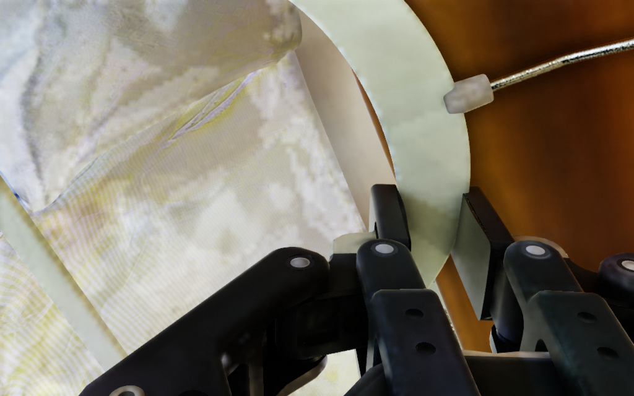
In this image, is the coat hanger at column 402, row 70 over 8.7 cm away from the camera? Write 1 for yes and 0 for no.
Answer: 1
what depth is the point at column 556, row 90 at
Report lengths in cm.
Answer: approx. 15.5 cm
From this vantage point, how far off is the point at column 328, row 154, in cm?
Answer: approx. 134.5 cm
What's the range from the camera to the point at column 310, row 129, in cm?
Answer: approx. 130.0 cm
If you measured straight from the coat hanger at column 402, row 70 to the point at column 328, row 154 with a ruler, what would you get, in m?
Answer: approx. 1.202 m
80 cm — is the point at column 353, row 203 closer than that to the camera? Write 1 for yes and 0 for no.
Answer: 0
